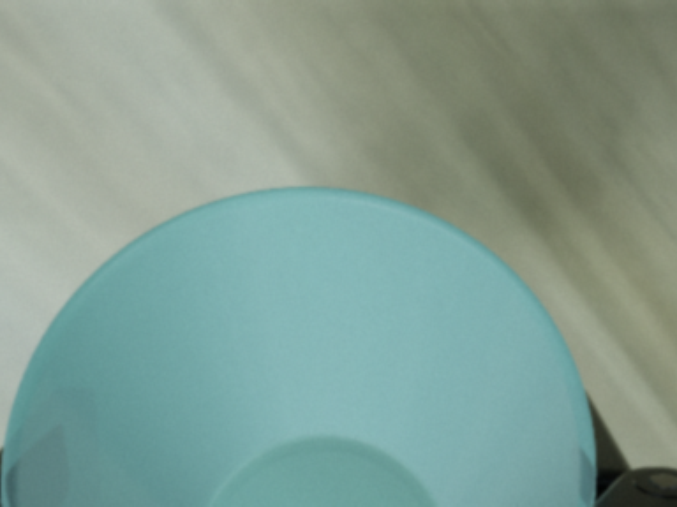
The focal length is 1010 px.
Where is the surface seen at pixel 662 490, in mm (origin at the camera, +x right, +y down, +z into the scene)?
(37, 27, 115)

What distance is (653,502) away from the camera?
0.369 feet

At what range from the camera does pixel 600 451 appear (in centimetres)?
13.2

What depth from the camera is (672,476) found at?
11.8cm

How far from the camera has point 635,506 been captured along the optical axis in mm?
112

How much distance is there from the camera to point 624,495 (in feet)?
0.38

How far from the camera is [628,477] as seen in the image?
0.12 metres

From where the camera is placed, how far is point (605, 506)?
11.2 centimetres

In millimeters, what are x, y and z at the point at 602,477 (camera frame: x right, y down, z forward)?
(33, 28, 126)

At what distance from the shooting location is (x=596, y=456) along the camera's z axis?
131mm

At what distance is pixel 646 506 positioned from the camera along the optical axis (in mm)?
112

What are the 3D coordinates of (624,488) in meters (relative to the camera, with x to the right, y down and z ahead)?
(0.033, 0.027, 0.116)
